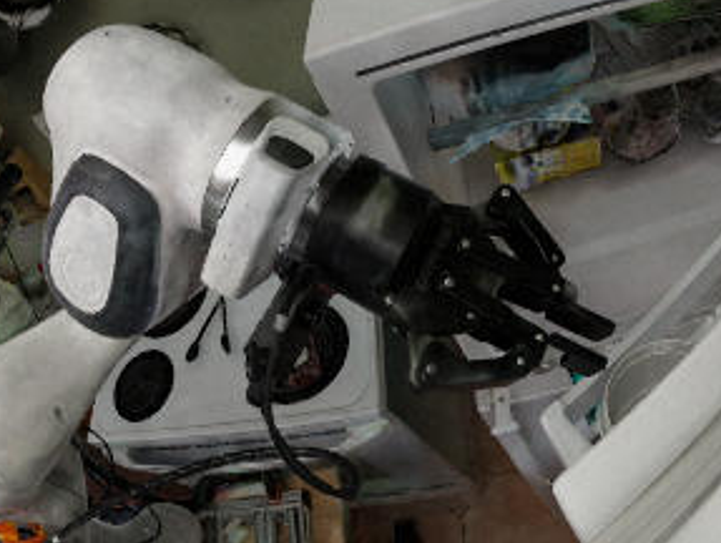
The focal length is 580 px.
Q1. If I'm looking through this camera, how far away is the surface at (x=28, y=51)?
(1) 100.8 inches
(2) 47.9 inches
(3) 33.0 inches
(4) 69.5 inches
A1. 2

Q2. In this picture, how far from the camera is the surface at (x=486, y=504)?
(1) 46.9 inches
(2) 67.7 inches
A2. 2

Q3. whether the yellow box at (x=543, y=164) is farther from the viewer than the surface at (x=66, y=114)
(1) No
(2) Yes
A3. 2

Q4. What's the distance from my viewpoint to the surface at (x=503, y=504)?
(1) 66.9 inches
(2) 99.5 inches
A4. 1

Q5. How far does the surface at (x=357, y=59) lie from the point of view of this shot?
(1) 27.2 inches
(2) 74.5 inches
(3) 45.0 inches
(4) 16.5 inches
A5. 4

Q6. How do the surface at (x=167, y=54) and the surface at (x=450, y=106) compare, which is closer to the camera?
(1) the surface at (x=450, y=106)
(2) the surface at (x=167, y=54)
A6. 2

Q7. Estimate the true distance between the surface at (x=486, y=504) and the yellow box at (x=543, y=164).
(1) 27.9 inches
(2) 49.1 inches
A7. 2

